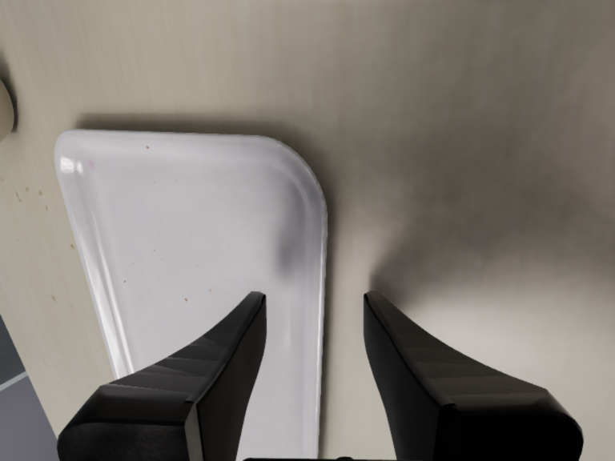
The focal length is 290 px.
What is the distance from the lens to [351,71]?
0.333 feet

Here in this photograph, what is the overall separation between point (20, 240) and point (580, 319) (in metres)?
0.43

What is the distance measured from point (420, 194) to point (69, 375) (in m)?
0.46

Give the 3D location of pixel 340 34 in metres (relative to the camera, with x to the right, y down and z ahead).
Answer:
(0.011, -0.068, 0.099)

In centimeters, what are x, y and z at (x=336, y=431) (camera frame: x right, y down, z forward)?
(1.6, 11.3, 16.2)

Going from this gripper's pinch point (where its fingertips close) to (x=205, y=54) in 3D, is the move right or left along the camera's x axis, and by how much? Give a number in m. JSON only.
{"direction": "left", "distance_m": 0.048}

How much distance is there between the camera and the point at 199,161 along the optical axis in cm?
14.0

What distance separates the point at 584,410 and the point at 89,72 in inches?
10.93

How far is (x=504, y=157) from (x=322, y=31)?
0.07m

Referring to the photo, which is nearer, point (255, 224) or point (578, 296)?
point (578, 296)

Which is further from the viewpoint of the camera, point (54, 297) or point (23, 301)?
point (23, 301)

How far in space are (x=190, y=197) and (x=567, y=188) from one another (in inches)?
6.07

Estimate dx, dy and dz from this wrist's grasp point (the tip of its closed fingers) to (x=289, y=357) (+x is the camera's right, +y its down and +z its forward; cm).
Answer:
(-1.3, 3.5, 3.6)

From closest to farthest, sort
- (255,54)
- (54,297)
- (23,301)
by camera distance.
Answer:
(255,54) < (54,297) < (23,301)

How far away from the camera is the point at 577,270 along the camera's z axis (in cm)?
8.9

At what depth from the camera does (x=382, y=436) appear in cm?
14.7

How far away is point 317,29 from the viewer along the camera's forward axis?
0.10m

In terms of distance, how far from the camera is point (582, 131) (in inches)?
3.12

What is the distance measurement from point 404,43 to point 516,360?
11.7cm

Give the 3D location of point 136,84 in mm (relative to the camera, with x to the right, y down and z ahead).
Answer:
(-90, -77, 151)

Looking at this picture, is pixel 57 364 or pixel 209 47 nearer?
pixel 209 47

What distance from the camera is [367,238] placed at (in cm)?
11.8

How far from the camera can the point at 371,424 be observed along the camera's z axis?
14.8cm

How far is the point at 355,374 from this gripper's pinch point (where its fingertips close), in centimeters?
4.8

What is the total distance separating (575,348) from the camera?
0.314 feet

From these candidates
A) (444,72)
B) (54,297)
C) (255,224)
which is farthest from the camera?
(54,297)

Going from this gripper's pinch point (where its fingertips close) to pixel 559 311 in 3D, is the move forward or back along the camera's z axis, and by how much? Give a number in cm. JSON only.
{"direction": "back", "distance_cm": 2.6}
